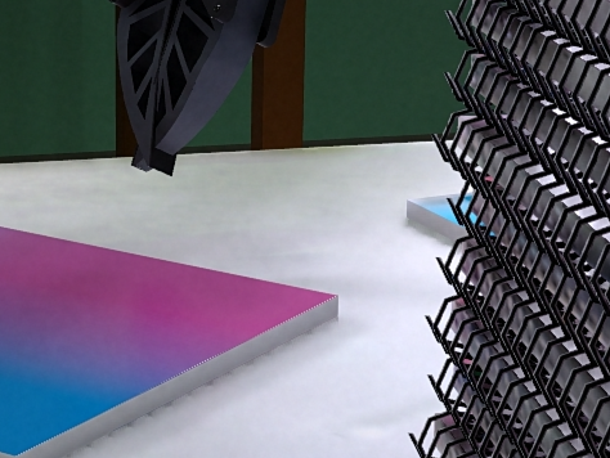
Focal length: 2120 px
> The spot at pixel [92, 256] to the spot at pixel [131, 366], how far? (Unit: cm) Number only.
11.9
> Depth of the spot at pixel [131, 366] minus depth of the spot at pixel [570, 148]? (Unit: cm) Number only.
33.4
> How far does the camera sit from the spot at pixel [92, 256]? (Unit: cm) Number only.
77.5
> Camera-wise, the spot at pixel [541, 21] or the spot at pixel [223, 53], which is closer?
spot at pixel [541, 21]
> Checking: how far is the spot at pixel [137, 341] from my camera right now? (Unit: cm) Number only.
68.5
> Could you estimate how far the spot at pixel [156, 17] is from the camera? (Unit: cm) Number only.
79.5
